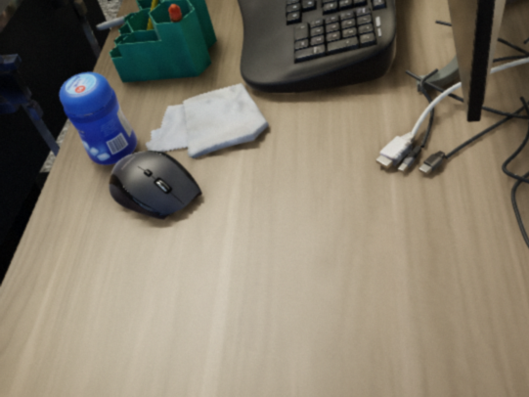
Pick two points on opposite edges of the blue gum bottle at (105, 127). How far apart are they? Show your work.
True size: about 5.4 cm
Opposite edges: (81, 139), (125, 118)
Apparent size = sqrt((125 - 81)^2 + (139 - 118)^2) = 49 px
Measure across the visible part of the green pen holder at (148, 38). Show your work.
True size: about 13.7 cm
Opposite edges: (111, 50), (211, 20)
Apparent size = sqrt((211 - 111)^2 + (50 - 20)^2) = 104 px
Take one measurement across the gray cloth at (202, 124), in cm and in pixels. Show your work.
True size: about 13.4 cm
Opposite edges: (150, 140), (258, 108)
Apparent size = sqrt((258 - 150)^2 + (140 - 108)^2) = 113 px
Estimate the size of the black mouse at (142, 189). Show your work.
True size: about 7.8 cm
Opposite edges: (121, 205), (180, 163)
Apparent size = sqrt((180 - 121)^2 + (205 - 163)^2) = 72 px
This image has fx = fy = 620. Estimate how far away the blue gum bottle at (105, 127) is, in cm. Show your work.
Depth = focal length * true size / apparent size = 620 * 5.4 / 49 = 68.3 cm
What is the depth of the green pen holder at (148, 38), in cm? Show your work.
Depth = focal length * true size / apparent size = 620 * 13.7 / 104 = 81.7 cm
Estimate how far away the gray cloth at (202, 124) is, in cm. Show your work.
Depth = focal length * true size / apparent size = 620 * 13.4 / 113 = 73.5 cm
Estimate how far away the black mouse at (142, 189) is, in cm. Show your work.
Depth = focal length * true size / apparent size = 620 * 7.8 / 72 = 67.2 cm
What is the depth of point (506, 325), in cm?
52.1
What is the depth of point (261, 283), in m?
0.58
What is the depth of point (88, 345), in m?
0.56
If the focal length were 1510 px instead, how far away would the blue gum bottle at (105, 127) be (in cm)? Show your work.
Depth = focal length * true size / apparent size = 1510 * 5.4 / 49 = 166.4 cm
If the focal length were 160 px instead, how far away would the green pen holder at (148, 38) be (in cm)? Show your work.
Depth = focal length * true size / apparent size = 160 * 13.7 / 104 = 21.1 cm
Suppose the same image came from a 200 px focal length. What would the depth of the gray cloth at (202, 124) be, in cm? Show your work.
Depth = focal length * true size / apparent size = 200 * 13.4 / 113 = 23.7 cm
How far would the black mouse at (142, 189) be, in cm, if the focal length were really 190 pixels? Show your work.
Depth = focal length * true size / apparent size = 190 * 7.8 / 72 = 20.6 cm
